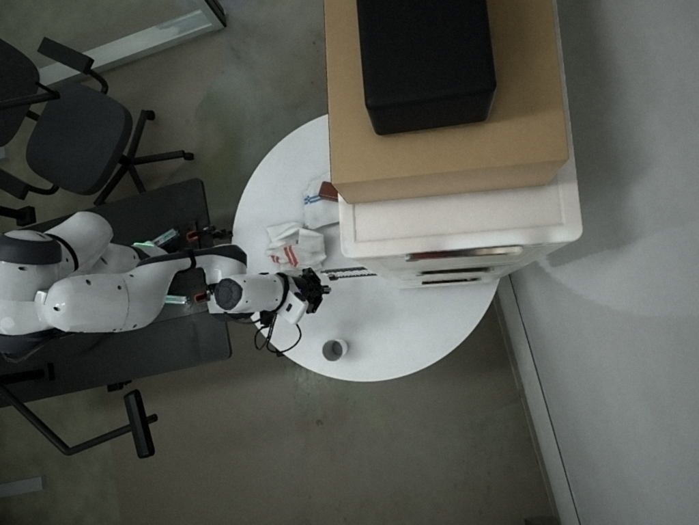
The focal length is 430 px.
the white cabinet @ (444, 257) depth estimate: 54 cm.
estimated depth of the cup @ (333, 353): 136 cm.
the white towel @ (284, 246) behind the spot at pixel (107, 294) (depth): 64 cm.
